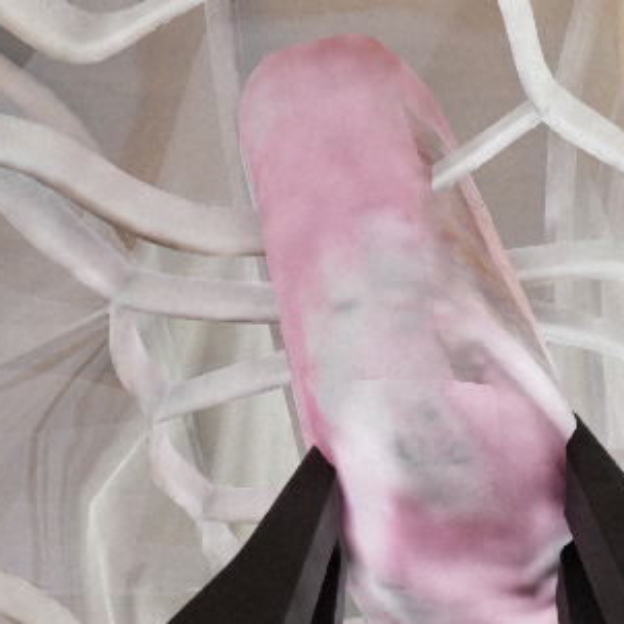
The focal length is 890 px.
Estimate depth: the spot at (412, 360).
a) 4.2 inches
b) 7.4 inches
-> a
What distance is there between the rolled pink garment located at (447, 449) and the spot at (184, 228)?
a) 1.4 inches
b) 2.2 inches
-> b
If I'm looking through this camera, how far away is the rolled pink garment located at (447, 449)?
a) 7.7 inches
b) 4.2 inches
c) 2.3 inches
-> b
Which has more distance from the camera: the spot at (449, 459) or the spot at (184, 228)?
a) the spot at (184, 228)
b) the spot at (449, 459)
-> a
